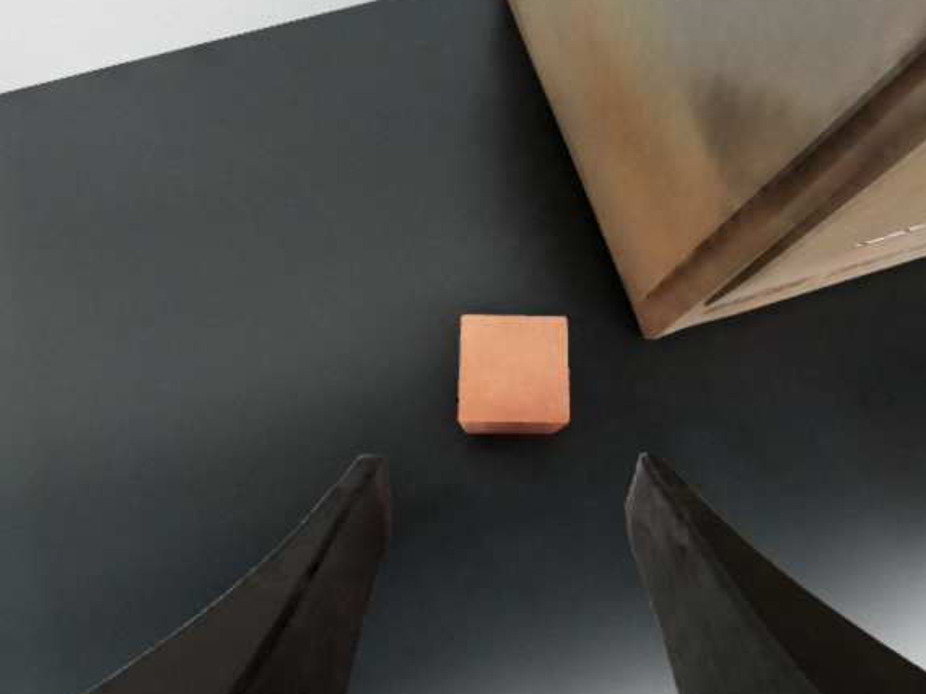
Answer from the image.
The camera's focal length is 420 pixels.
If we only count the gripper's forward direction, how far is the point at (360, 101) from the fingertips (centimetres)? Round it. Tell me briefly.
=> 15 cm in the pointing direction.
Where does the point at (360, 101) sit laterally compared with the fingertips (centimetres)? Round it. Tell me briefly.
=> Best guess: 7 cm left.
Camera distance of the orange cube block @ (513, 399) (centimetres)? Round it. Tell me briefly.
=> Around 13 cm.
how much do we translate the arm in the plane perpendicular to the gripper's axis to target the orange cube block @ (513, 399)
Measure in centimetres. Round it. Tell me briefly.
=> Correction is 0 cm right and 1 cm up.
Distance of the point at (466, 237) from the lens (centimetres)? Round it. Tell me briefly.
=> The depth is 18 cm.
The point at (466, 237) on the left side of the tool? Yes or no?
=> Yes.
